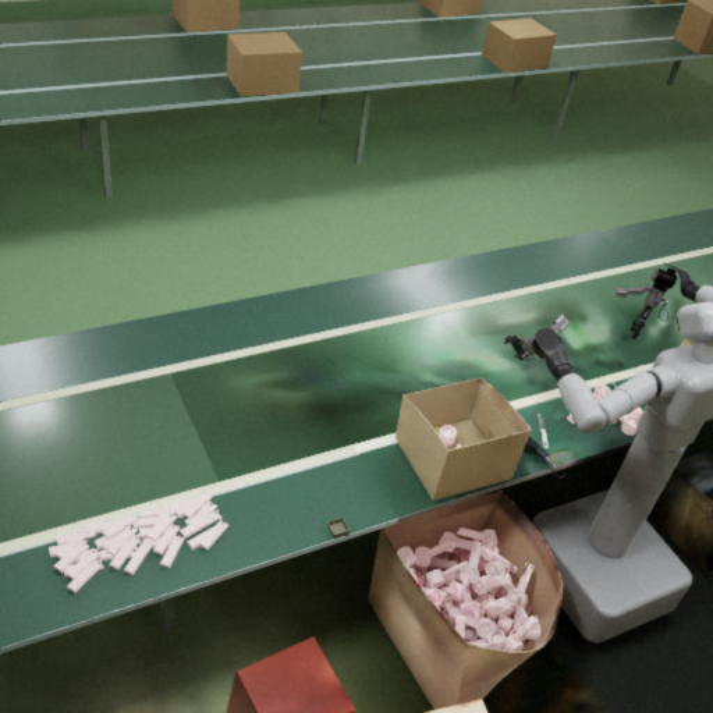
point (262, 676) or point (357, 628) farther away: Point (357, 628)
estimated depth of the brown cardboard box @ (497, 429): 3.06 meters
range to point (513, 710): 3.19 meters
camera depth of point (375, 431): 3.14 meters
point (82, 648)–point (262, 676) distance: 0.84 meters
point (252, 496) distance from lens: 2.85 meters
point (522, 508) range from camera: 3.91 meters
